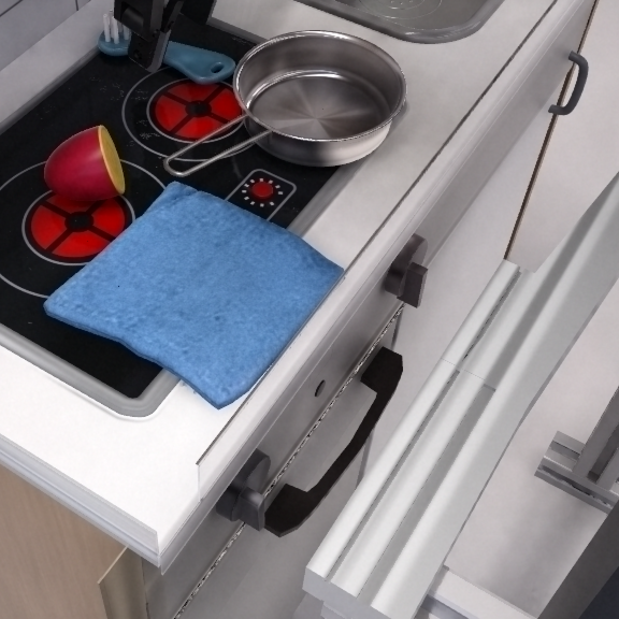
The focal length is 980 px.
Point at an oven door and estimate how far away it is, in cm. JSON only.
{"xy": [387, 369], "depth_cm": 69.5}
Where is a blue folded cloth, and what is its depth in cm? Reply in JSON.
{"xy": [192, 296], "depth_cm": 49.8}
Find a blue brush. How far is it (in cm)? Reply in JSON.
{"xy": [205, 66], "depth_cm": 61.3}
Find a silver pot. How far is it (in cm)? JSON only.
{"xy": [326, 88], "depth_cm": 60.6}
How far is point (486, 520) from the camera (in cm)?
100.7
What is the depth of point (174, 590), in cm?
53.1
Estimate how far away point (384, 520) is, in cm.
36.6
